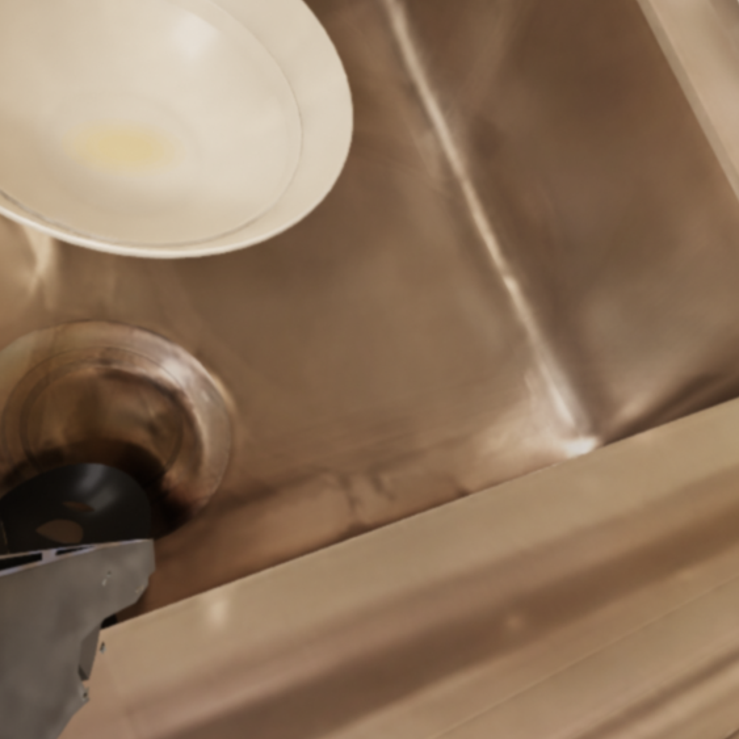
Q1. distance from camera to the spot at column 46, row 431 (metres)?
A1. The depth is 0.346 metres.

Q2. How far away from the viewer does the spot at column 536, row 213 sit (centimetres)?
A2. Close to 44.3 centimetres.

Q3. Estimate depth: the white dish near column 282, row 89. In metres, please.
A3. It's 0.390 metres away.

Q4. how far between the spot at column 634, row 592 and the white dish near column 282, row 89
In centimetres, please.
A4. About 28.0 centimetres, straight-line.

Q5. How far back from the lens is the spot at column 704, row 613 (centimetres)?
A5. The spot at column 704, row 613 sits about 23.1 centimetres away.

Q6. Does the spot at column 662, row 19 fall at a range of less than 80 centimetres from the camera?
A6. yep

